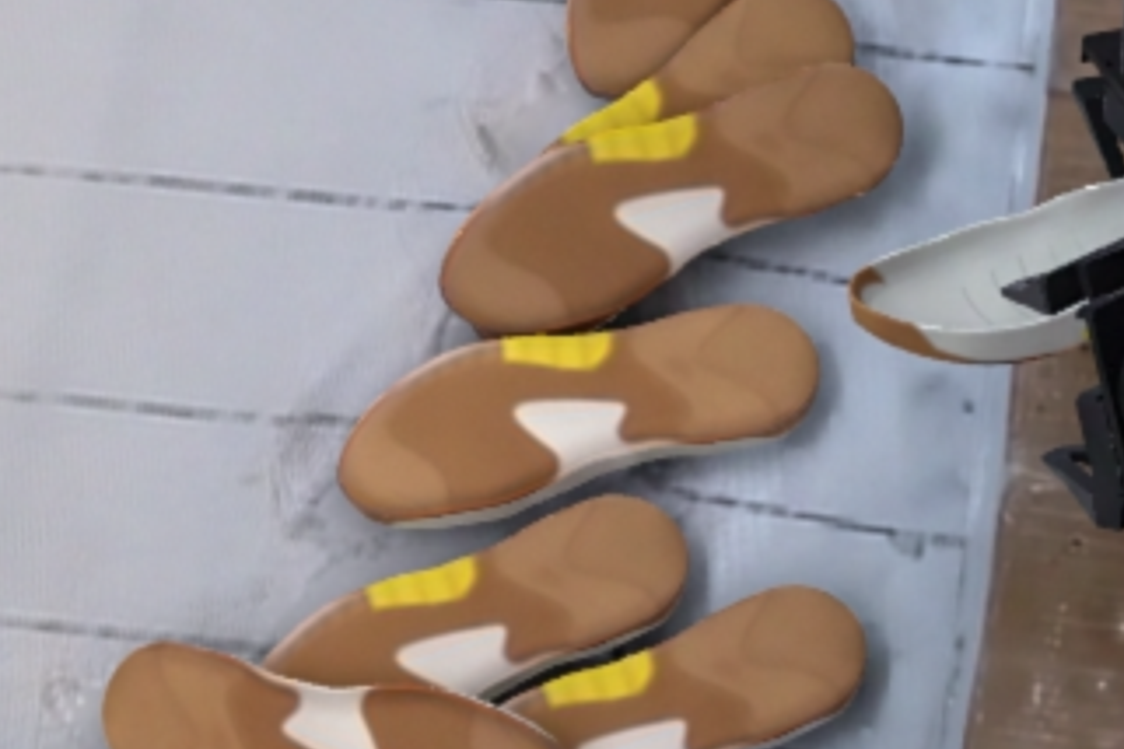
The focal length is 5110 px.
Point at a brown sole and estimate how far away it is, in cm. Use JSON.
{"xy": [509, 253], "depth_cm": 278.6}
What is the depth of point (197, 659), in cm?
273.1
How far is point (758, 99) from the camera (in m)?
2.790
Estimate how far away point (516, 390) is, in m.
2.779
